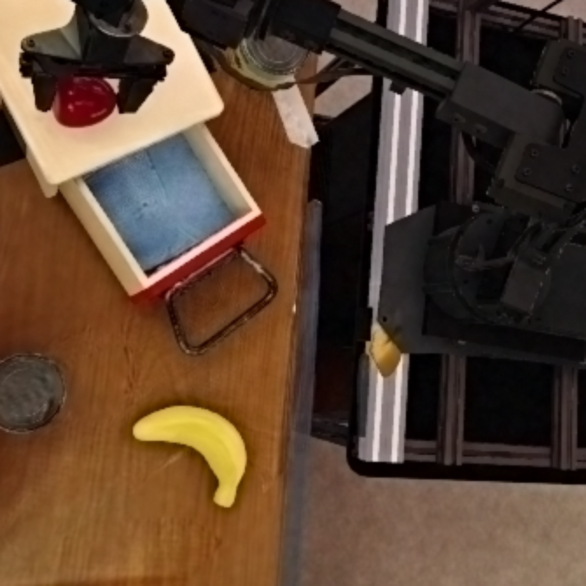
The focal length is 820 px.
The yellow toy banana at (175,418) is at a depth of 27.4 inches.
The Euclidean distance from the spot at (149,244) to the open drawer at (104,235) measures 2.0 inches.
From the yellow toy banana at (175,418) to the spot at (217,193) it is 7.5 inches.
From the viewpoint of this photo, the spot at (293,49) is 28.5 inches away.
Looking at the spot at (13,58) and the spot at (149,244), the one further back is the spot at (149,244).
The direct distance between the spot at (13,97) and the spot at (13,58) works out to 1.2 inches.
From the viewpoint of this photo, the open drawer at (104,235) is 25.5 inches away.
